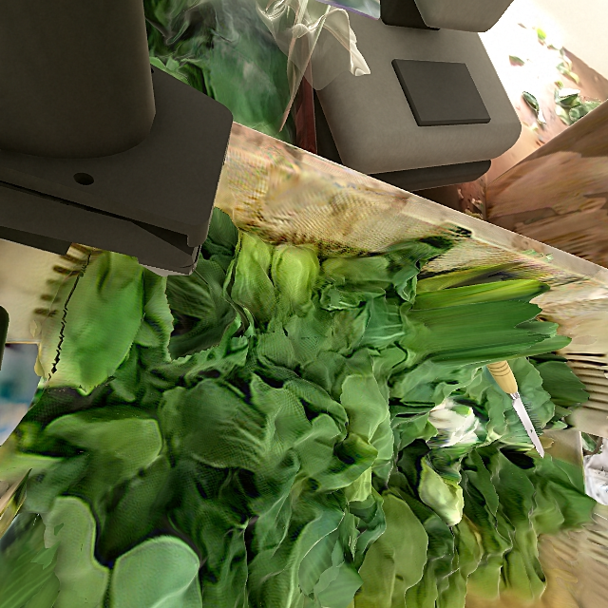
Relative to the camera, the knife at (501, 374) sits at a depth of 28 centimeters.
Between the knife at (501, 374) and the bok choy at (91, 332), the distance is 44 centimeters.
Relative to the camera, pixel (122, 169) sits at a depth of 6 centimeters.
